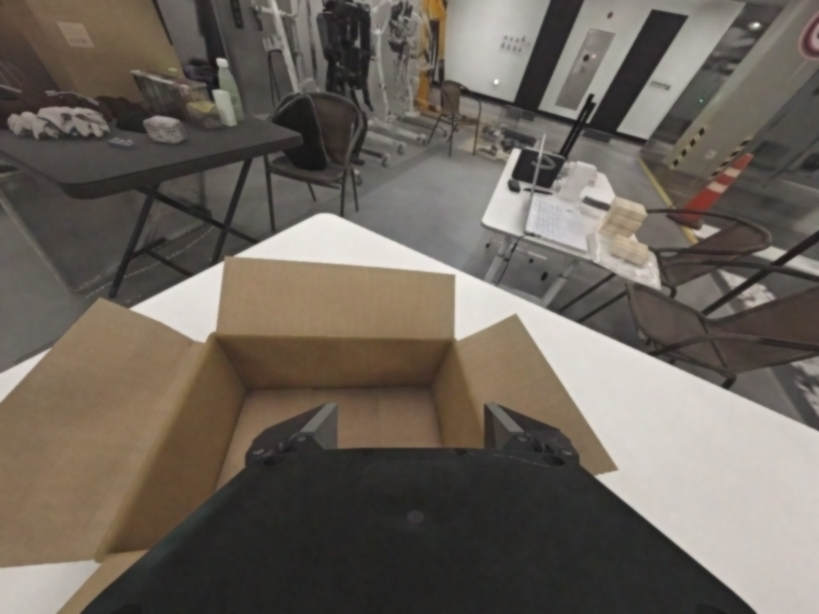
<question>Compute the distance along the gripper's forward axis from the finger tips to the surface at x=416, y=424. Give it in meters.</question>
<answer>0.14 m</answer>
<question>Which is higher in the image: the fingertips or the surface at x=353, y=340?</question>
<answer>the surface at x=353, y=340</answer>
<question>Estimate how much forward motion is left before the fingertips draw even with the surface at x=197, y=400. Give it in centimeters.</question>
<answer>4 cm</answer>
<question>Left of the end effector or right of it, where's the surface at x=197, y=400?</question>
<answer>left</answer>
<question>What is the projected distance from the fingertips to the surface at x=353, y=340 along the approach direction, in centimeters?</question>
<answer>9 cm</answer>
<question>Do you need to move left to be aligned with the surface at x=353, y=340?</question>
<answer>yes</answer>
